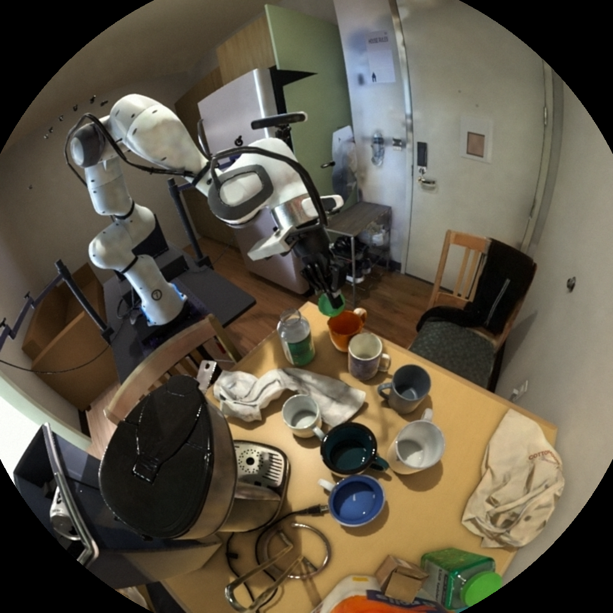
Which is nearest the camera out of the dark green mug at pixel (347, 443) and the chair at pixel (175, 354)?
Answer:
The dark green mug
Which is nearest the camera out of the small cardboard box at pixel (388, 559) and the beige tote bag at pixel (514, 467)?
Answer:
The small cardboard box
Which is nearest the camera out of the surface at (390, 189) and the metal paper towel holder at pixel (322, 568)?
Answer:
The metal paper towel holder at pixel (322, 568)
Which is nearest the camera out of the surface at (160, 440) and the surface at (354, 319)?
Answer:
The surface at (160, 440)
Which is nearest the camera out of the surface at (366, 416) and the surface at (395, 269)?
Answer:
The surface at (366, 416)
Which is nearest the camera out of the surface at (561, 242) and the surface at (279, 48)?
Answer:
The surface at (561, 242)
